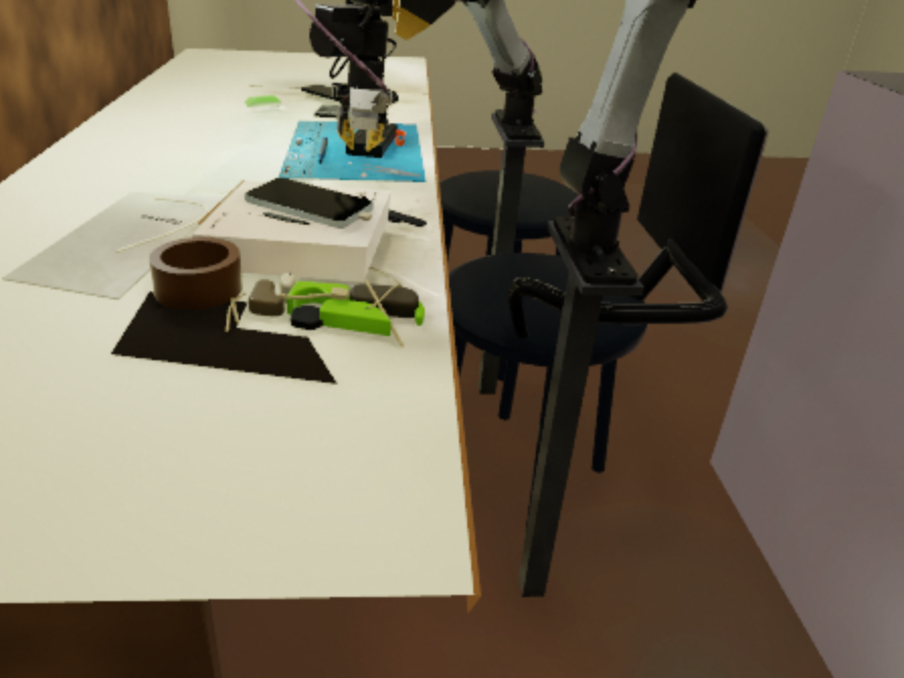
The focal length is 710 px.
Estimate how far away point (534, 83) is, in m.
1.435
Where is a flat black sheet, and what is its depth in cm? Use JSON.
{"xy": [176, 341], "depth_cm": 73.9}
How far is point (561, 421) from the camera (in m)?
1.115
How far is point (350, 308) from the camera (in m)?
0.777
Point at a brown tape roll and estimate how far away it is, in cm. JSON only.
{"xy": [178, 288], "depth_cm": 78.0}
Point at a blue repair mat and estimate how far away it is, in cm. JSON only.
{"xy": [395, 158], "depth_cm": 129.1}
